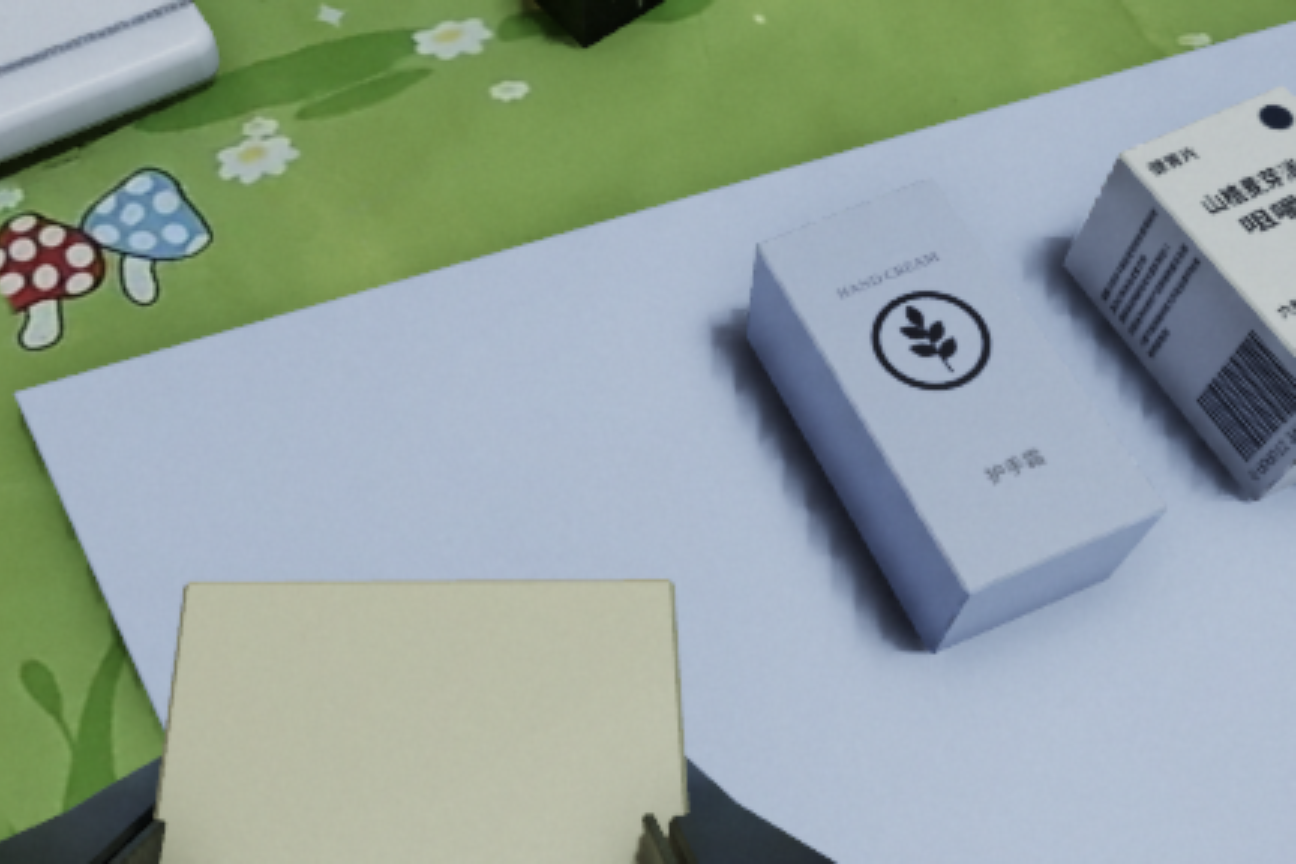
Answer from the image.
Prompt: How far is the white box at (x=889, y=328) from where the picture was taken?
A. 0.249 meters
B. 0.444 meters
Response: A

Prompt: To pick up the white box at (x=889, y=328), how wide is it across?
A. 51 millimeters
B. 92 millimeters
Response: A

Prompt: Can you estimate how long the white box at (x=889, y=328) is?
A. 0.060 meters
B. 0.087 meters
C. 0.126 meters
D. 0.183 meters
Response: B

